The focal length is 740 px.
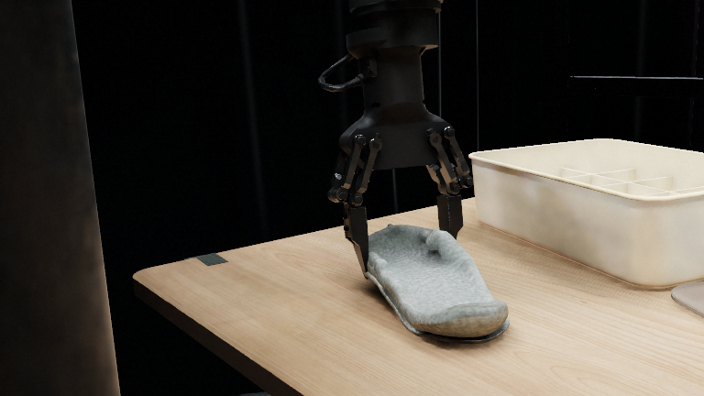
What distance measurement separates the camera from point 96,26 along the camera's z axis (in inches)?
62.94

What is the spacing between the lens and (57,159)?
10.66 inches

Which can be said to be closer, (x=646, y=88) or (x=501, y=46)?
(x=646, y=88)

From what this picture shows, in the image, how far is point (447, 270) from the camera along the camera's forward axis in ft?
1.881

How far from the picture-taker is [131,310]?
1.718 m

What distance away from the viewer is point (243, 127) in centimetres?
167.7

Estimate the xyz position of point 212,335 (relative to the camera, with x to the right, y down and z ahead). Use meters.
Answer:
(-0.103, 0.101, 0.545)

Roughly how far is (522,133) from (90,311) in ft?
6.382

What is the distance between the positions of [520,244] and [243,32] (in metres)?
1.105

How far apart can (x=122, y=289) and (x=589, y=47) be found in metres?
1.365

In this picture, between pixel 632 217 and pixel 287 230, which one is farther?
pixel 287 230

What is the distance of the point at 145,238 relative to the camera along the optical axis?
172.6 cm

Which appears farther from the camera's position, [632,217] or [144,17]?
[144,17]

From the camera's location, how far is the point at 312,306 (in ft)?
1.928

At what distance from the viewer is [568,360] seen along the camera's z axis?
46.9 centimetres

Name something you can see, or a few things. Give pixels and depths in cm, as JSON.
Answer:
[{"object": "cream divided box", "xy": [592, 223], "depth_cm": 62.3}]

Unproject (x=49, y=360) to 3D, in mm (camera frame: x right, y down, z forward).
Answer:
(-111, 60, 270)

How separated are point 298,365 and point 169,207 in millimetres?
1326
